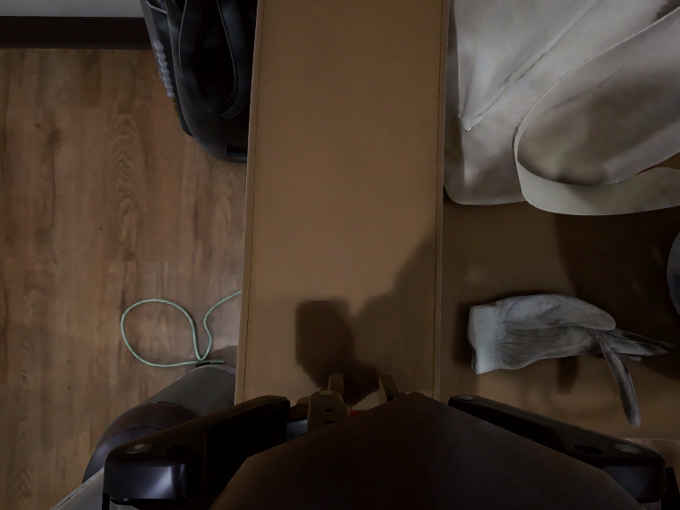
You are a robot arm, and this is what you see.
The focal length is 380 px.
sensor-to-point (206,505) distance ... 7.4 cm
point (655,203) depth (from camera) ... 28.5 cm
d(point (502,101), point (435,508)) ... 30.8 cm
farther object (point (114,474) | point (575,31)) ... Point (575,31)
